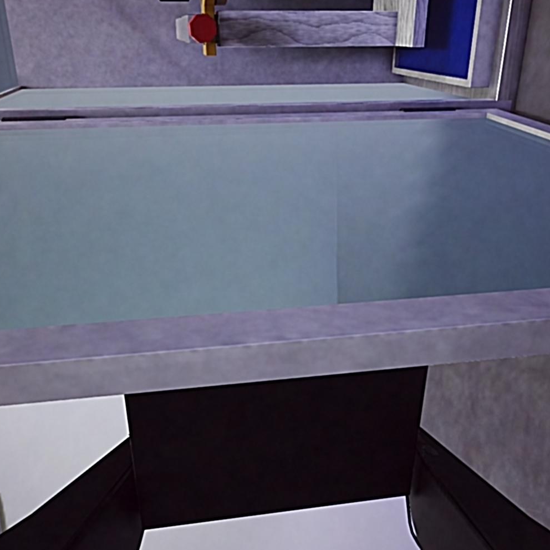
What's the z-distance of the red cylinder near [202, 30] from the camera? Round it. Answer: approximately 31 cm
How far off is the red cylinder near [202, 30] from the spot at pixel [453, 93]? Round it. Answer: approximately 17 cm
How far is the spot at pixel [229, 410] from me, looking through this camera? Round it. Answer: approximately 10 cm
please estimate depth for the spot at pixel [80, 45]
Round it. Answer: approximately 41 cm
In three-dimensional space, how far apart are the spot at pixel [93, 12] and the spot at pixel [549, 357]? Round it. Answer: approximately 37 cm
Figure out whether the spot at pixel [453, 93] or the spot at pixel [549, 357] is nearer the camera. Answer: the spot at pixel [549, 357]
